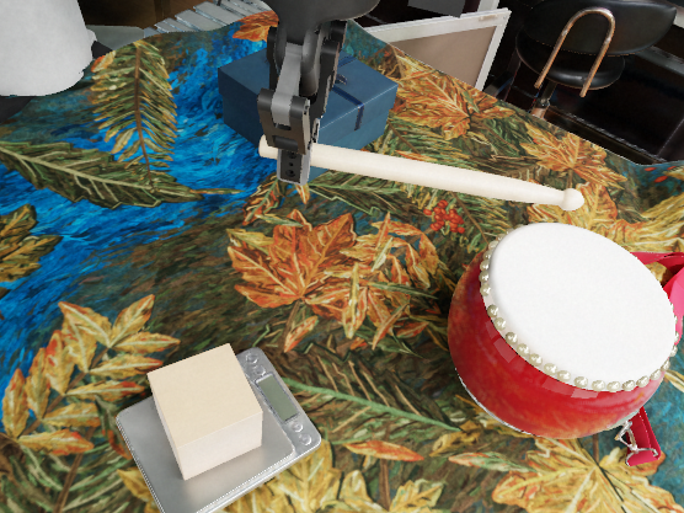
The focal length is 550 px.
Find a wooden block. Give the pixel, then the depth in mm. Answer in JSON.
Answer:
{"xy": [214, 394], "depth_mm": 379}

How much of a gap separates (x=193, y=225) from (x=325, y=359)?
0.204 metres

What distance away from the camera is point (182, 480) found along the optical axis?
1.296 feet

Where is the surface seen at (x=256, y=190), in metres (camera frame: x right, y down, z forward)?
(-0.095, -0.073, 0.628)

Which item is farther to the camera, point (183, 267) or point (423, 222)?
point (423, 222)

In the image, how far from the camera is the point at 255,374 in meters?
0.465

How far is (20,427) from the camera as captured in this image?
42.3cm

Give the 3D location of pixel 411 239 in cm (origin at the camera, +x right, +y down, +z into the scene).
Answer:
(7.7, -1.9, 60.9)

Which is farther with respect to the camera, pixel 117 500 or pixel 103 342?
pixel 103 342

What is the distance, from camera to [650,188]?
721 millimetres

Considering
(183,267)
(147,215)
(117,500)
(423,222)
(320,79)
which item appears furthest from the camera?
(423,222)

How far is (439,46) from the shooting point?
119.8 centimetres

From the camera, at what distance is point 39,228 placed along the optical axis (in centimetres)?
55.2

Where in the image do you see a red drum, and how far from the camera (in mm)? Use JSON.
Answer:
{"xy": [559, 359], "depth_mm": 393}

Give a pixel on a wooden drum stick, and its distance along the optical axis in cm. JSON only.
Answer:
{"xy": [495, 182], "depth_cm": 37.5}

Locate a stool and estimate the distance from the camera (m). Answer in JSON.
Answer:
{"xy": [565, 32], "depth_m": 1.300}

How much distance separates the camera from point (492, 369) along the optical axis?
424 mm

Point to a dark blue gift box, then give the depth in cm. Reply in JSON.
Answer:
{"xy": [247, 127], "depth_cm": 66.8}

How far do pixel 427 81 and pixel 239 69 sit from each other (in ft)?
0.990

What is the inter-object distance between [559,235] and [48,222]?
0.483 m

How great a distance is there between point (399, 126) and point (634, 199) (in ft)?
1.051

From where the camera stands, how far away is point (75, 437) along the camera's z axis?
0.422 m
